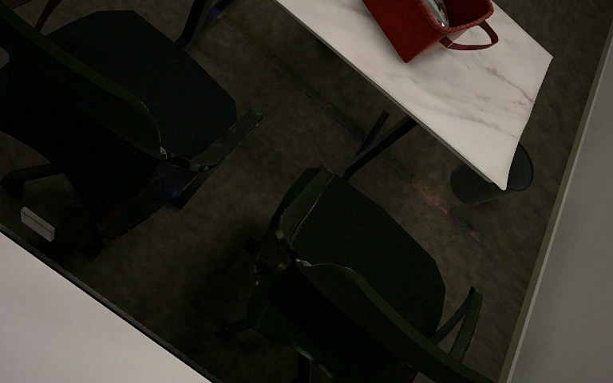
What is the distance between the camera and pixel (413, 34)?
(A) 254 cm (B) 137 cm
B
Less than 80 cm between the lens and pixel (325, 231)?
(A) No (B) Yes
A
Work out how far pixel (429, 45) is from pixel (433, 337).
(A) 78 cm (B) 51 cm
A
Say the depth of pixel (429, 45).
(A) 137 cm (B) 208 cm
A
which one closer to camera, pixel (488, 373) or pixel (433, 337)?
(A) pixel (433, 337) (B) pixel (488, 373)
A
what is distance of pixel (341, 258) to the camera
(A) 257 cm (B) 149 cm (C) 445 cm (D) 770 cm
B
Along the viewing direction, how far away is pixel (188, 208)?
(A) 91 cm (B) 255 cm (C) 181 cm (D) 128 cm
C
